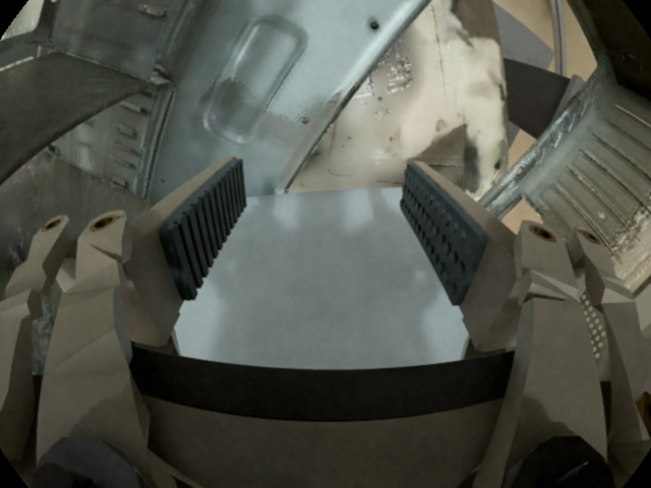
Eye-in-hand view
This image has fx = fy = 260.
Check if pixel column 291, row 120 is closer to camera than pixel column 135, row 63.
no
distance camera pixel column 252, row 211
0.164 metres
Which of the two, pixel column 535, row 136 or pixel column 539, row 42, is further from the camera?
pixel column 539, row 42
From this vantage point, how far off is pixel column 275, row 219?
0.157 metres
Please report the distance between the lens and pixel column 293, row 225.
0.152 metres
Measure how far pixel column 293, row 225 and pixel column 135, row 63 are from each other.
0.127 metres
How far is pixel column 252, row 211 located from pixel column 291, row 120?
0.062 metres
